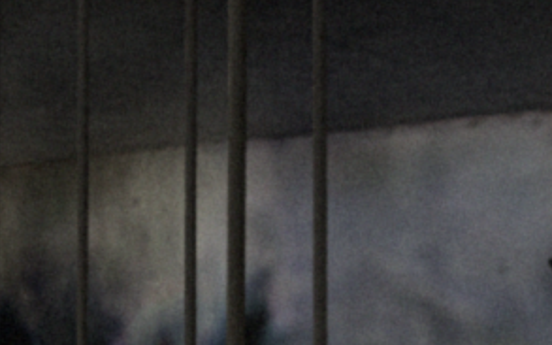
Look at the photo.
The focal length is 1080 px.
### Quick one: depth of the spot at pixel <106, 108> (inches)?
around 16.3 in

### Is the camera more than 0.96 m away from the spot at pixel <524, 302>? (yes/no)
no

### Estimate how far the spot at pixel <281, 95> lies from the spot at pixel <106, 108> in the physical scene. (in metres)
around 0.076 m

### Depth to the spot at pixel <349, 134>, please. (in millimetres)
around 448 mm

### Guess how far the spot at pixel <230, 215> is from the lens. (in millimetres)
around 96 mm

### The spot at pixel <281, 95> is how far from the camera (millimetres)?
around 381 mm

